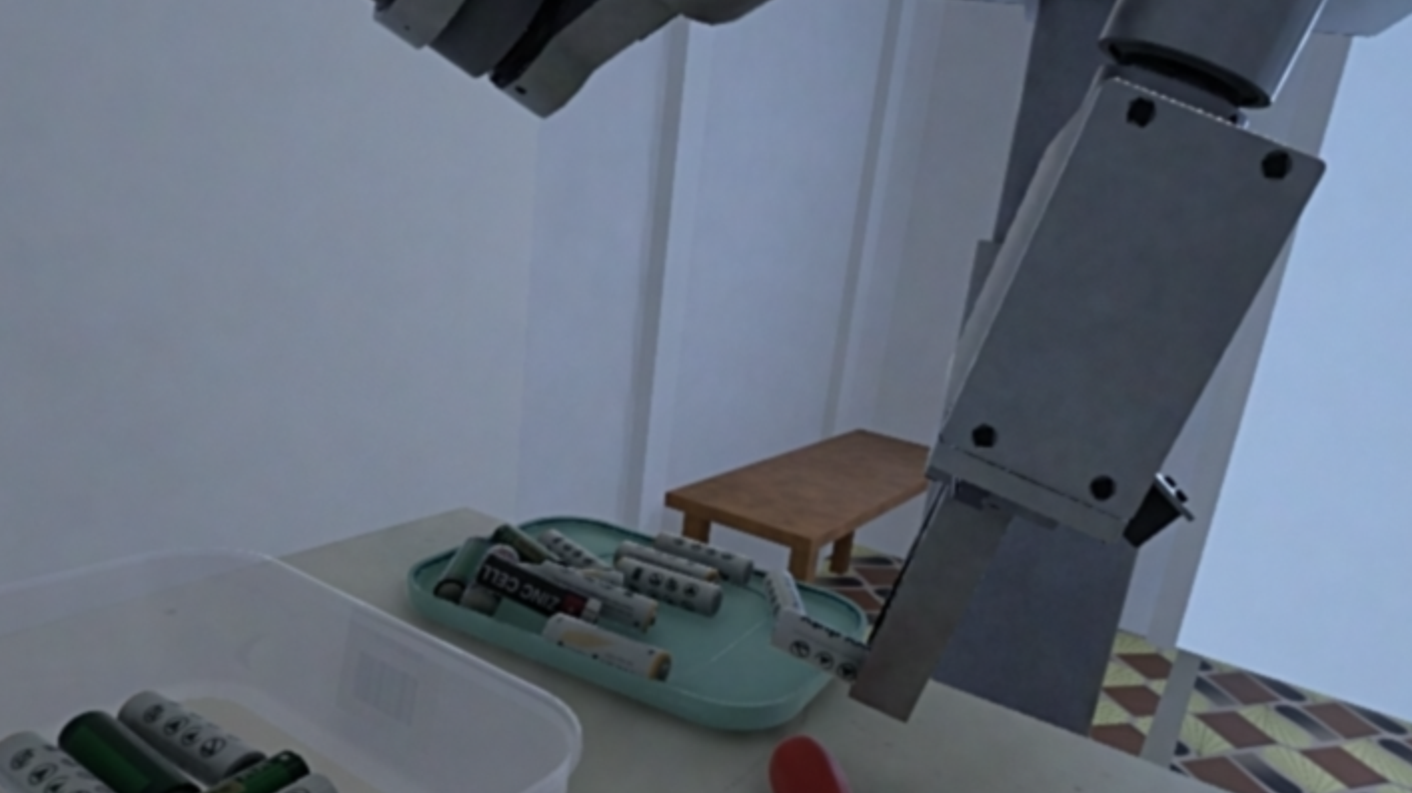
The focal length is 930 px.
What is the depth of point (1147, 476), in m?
0.192
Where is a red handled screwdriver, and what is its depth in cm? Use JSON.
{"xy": [809, 784], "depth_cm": 27.1}
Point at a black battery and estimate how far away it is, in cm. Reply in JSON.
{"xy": [558, 596], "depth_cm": 36.3}
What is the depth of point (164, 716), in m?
0.263
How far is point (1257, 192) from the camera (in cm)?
17.5
